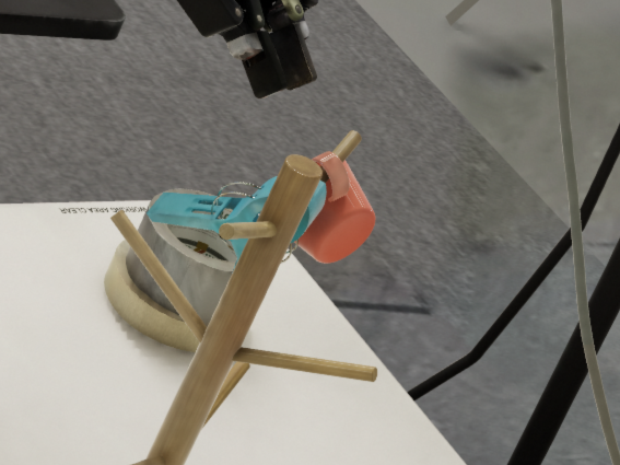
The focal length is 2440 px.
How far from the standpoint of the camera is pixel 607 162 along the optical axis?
6.814ft

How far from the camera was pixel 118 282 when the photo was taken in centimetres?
181.6

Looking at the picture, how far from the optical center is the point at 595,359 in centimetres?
129.8

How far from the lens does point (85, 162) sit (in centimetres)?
345.2

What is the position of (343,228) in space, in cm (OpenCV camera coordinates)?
(2.0, -0.3, 143.7)

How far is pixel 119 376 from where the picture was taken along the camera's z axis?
1.754 m

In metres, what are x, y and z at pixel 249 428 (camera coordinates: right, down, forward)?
(-0.043, 0.141, 1.765)

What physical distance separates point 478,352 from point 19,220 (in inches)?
20.70

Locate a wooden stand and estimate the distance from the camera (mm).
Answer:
(225, 339), 1419 mm

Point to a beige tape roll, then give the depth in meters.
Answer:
[145, 318], 1.803 meters

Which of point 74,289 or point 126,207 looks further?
point 126,207

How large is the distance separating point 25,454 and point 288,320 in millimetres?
328

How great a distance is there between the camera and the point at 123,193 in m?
3.424

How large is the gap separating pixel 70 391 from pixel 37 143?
1754 mm

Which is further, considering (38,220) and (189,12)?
(38,220)

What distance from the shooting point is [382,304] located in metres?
3.453

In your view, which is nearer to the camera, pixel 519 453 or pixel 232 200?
pixel 232 200

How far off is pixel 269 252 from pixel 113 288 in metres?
0.454

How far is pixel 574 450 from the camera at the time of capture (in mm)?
3340
